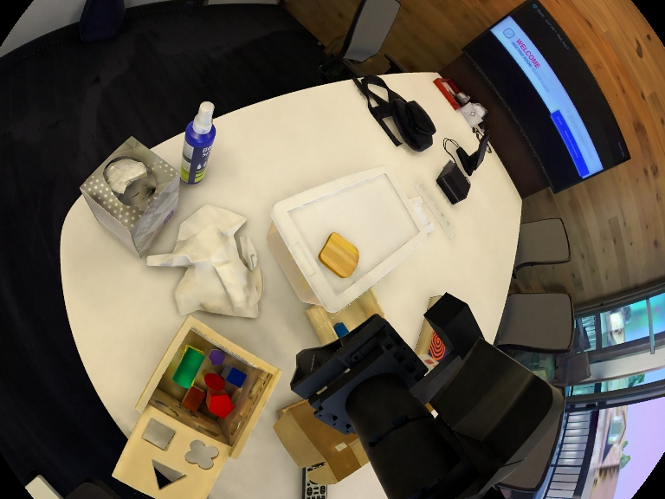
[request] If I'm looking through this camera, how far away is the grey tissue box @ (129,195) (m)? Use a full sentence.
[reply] The camera's distance to the grey tissue box @ (129,195) comes out to 0.331 m.
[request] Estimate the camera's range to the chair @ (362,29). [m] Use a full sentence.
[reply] From the viewpoint of this photo, the chair @ (362,29) is 1.067 m away.
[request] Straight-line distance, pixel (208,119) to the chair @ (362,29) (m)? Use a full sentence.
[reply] The actual distance between pixel (208,119) and the chair @ (362,29) is close to 1.253 m.
